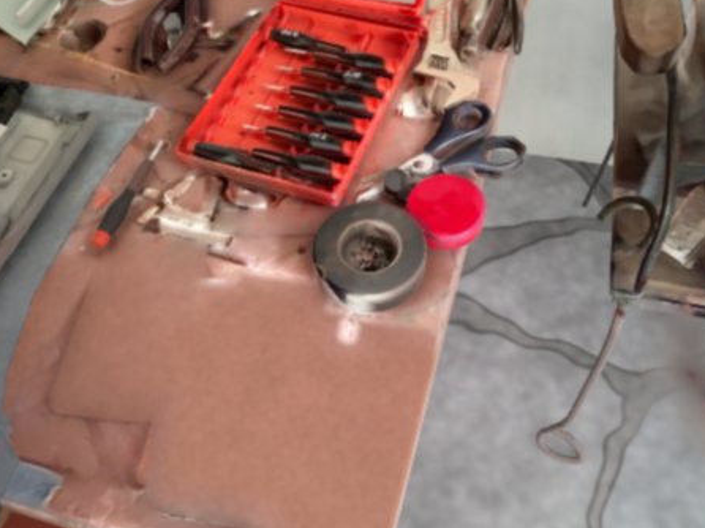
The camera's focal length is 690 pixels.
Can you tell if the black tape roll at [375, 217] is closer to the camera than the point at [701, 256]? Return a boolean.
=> true
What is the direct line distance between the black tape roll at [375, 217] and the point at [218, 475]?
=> 19.5 cm
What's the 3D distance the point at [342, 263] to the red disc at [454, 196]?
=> 9.8 cm
